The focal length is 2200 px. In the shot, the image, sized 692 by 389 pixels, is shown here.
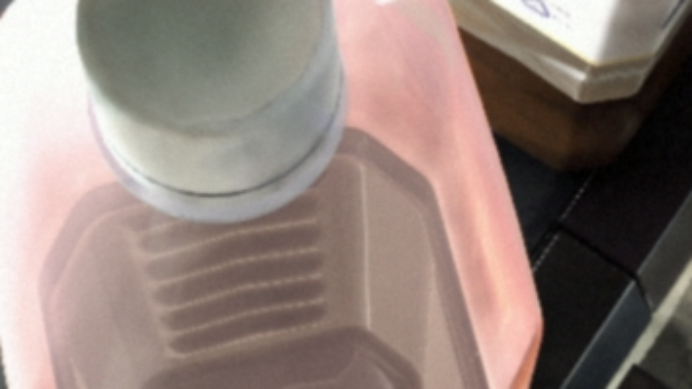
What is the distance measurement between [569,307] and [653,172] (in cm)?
4.3

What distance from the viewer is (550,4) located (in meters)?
0.480

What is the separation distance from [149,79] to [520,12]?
25.2 centimetres

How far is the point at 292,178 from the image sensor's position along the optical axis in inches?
10.58

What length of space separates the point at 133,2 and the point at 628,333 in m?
0.335

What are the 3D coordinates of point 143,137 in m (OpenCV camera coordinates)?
(-0.023, -0.007, 0.253)

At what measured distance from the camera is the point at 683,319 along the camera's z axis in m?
0.850

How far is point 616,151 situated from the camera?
0.555m

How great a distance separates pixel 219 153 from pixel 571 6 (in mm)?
234

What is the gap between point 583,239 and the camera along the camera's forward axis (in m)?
0.564

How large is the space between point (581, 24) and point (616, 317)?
4.24 inches

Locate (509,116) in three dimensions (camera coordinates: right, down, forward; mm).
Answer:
(41, -20, 553)

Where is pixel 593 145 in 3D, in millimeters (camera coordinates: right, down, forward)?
(61, -12, 547)

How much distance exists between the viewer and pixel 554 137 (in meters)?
0.547

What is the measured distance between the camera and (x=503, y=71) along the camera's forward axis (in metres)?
0.534

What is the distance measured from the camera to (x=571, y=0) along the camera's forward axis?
0.473m

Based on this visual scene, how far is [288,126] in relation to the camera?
0.833 feet
